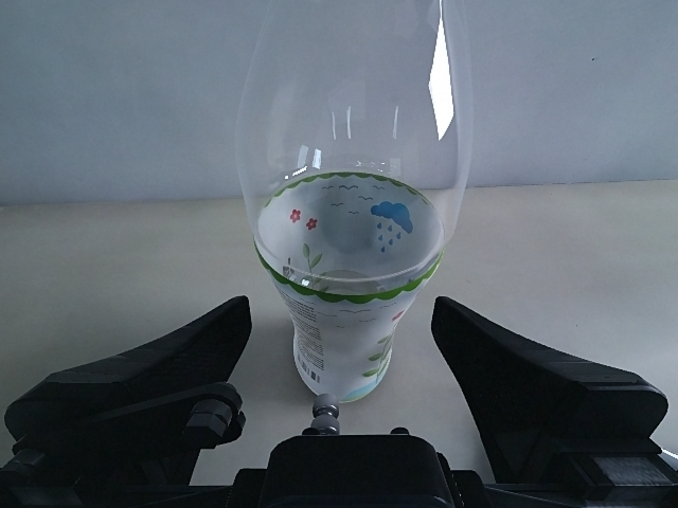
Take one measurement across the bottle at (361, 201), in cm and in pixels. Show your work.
Actual span: about 5.2 cm
Endpoints: (244, 201), (461, 201)
Span in the image = 461 - 244 = 217 px
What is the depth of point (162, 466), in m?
0.063
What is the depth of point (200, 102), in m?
0.256
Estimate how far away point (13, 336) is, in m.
0.192
